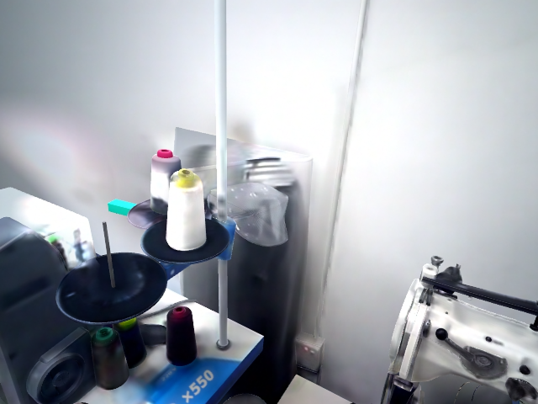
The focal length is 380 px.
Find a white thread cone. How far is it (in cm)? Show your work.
Position in the image: (186, 222)
Edge pixels: (181, 169), (186, 249)
Span in pixels = √((186 − 181)² + (249 − 169)²) = 80 px
True span ≈ 12.7 cm
Distance from the camera = focal length × true span ÷ span in pixels = 380 × 12.7 ÷ 80 = 60.3 cm
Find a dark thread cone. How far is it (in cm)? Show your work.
Position in the image: (181, 335)
Edge pixels: (166, 336), (194, 336)
Span in pixels = 194 − 166 = 28 px
True span ≈ 5.7 cm
Distance from the camera = focal length × true span ÷ span in pixels = 380 × 5.7 ÷ 28 = 77.4 cm
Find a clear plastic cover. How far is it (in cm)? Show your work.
Position in the image: (268, 225)
Edge pixels: (257, 182), (257, 244)
Span in pixels = 244 − 182 = 62 px
True span ≈ 14.6 cm
Distance from the camera = focal length × true span ÷ span in pixels = 380 × 14.6 ÷ 62 = 89.5 cm
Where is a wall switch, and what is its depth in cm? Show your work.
Position in the image: (309, 352)
Edge pixels: (295, 347), (323, 355)
Span in pixels = √((323 − 295)² + (355 − 347)²) = 29 px
True span ≈ 9.8 cm
Distance from the camera = focal length × true span ÷ span in pixels = 380 × 9.8 ÷ 29 = 128.4 cm
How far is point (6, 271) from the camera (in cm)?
55.0
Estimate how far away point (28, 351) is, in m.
0.62
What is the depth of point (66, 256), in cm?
69.9
